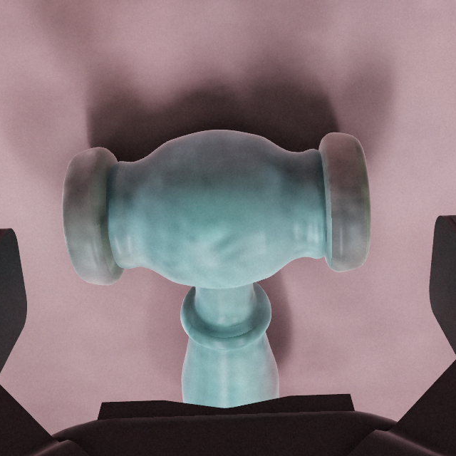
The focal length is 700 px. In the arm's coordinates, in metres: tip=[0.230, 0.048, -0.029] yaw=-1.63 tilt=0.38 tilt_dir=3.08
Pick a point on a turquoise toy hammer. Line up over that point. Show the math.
Turquoise toy hammer: pixel (193, 203)
Where the gripper would land: (227, 241)
Offset right in the image ~ -0.006 m
Offset up in the image ~ 0.007 m
Image right, in the arm's axes = (cos(yaw), sin(yaw)) = (cos(-1.63), sin(-1.63)) = (-0.059, -0.998)
Image up, in the arm's axes = (-sin(yaw), cos(yaw)) = (0.998, -0.059)
Move = offset right * image right + offset up * image up = -0.006 * (-0.059, -0.998) + 0.007 * (0.998, -0.059) = (0.007, 0.006) m
New position = tip + move = (0.230, 0.048) + (0.007, 0.006) = (0.237, 0.054) m
Distance to move = sqrt(0.007**2 + 0.006**2) = 0.009 m
Lined up already (within 0.02 m)? 0.009 < 0.02, so yes
